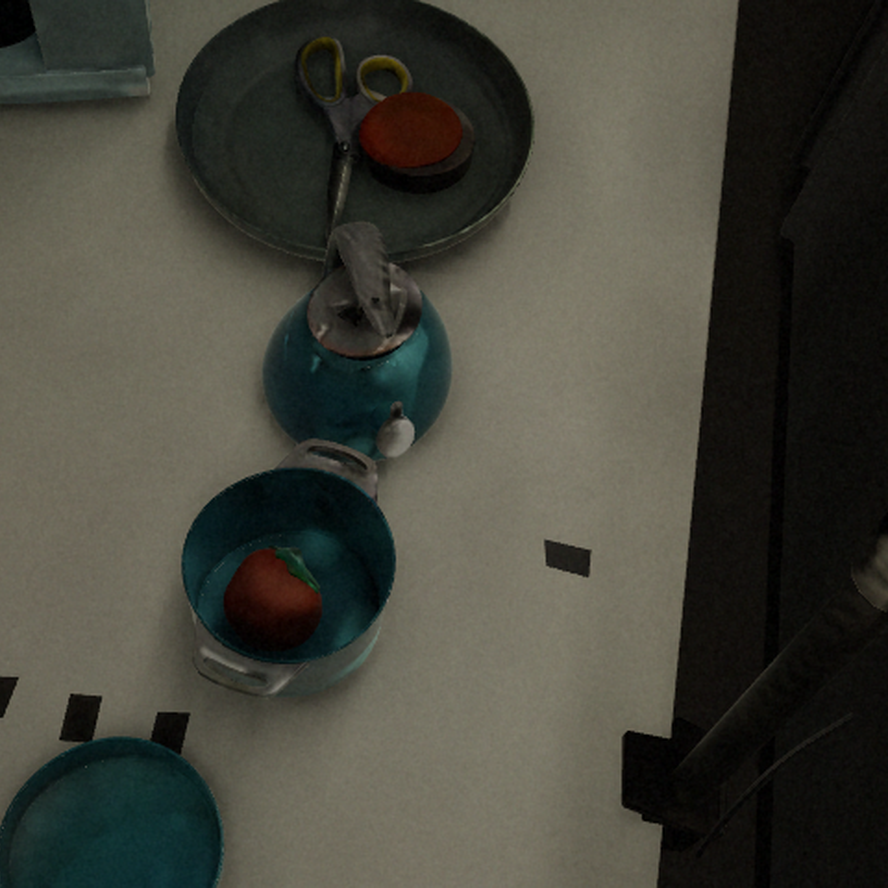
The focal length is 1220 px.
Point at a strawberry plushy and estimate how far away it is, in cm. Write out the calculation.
Location: (272, 591)
Endpoints: (272, 546), (272, 650)
Apparent span = 650 - 546 = 104 px
Actual span ≈ 6.1 cm
Depth = focal length * actual span / apparent span = 1220 * 6.1 / 104 = 71.6 cm
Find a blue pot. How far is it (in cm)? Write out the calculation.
Location: (272, 505)
Endpoints: (276, 466), (305, 695)
Apparent span = sqrt((305 - 276)^2 + (695 - 466)^2) = 231 px
Actual span ≈ 12.8 cm
Depth = focal length * actual span / apparent span = 1220 * 12.8 / 231 = 67.6 cm
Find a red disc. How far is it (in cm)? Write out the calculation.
Location: (430, 143)
Endpoints: (361, 143), (475, 143)
Apparent span = 475 - 361 = 114 px
Actual span ≈ 8.2 cm
Depth = focal length * actual span / apparent span = 1220 * 8.2 / 114 = 87.8 cm
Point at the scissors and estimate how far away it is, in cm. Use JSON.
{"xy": [345, 135], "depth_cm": 87.2}
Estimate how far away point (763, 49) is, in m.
2.064
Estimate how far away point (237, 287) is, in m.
0.822
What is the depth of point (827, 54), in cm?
207.0
